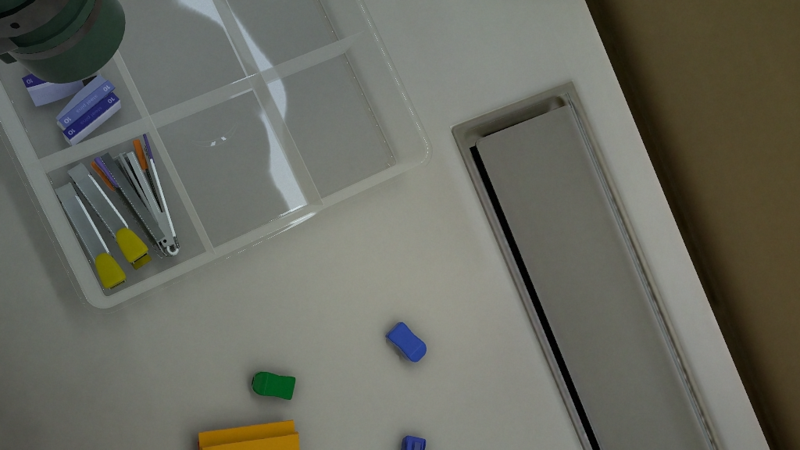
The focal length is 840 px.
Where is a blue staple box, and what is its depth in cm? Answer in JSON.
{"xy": [81, 106], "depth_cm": 66.1}
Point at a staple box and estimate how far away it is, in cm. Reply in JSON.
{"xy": [105, 112], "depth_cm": 66.7}
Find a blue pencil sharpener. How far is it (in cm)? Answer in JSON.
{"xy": [405, 343], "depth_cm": 72.9}
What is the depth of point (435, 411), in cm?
74.6
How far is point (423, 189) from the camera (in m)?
0.766
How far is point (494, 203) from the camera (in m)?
0.788
